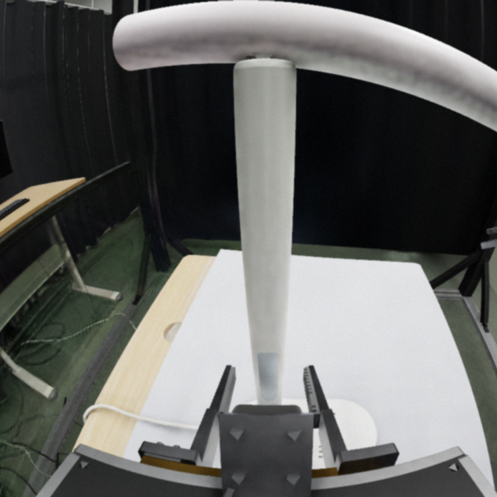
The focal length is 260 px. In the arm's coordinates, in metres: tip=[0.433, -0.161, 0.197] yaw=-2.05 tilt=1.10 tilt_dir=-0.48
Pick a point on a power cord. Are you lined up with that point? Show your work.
Power cord: at (183, 426)
Where the gripper would land if lowered vertically: (270, 436)
Error right in the picture ≈ -0.110 m
Error up in the picture ≈ 0.001 m
Picture right, in the arm's axes = (cos(yaw), sin(yaw)) = (cos(-2.05), sin(-2.05)) = (-0.461, -0.887)
Picture up, in the arm's axes = (-sin(yaw), cos(yaw)) = (0.887, -0.461)
Move = error right × picture right + error up × picture up = -0.110 × (-0.461, -0.887) + 0.001 × (0.887, -0.461) = (0.052, 0.097) m
Target = tip + move = (0.433, -0.161) + (0.052, 0.097) = (0.485, -0.064) m
Length of the move = √(0.052² + 0.097²) = 0.110 m
Lined up (within 0.02 m)? 0.110 ≥ 0.02, so no
